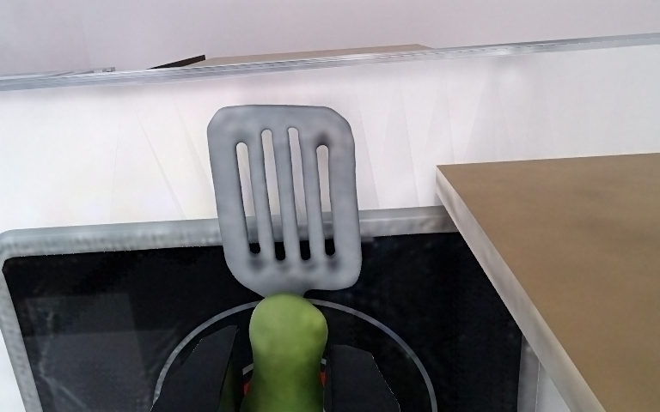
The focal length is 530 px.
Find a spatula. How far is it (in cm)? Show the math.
Position in the image: (279, 339)
Opposite edges: (226, 261), (361, 253)
Apparent size = √((361 − 226)² + (261 − 253)²) = 135 px
Real size ≈ 3.3 cm
Distance = focal length × real size / apparent size = 530 × 3.3 / 135 = 13.0 cm
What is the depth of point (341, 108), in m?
0.17
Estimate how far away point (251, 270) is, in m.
0.13
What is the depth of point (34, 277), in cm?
18.3
